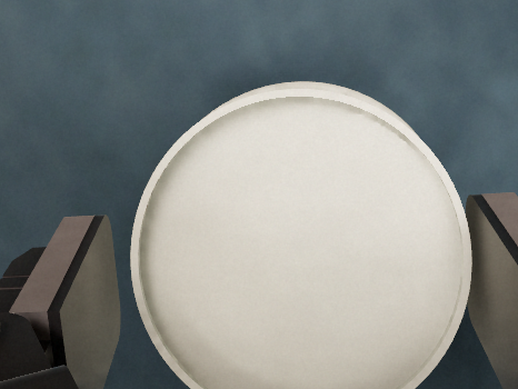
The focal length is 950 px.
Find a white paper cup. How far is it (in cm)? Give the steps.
Location: (287, 309)
Edge pixels: (180, 137), (423, 381)
Span in pixels = sqrt((423 - 180)^2 + (381 - 137)^2) = 344 px
Actual span ≈ 5.3 cm
Depth = focal length * actual span / span in pixels = 950 * 5.3 / 344 = 14.6 cm
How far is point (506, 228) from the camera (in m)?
0.13
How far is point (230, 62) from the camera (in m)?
0.25
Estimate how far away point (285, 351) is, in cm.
14.8
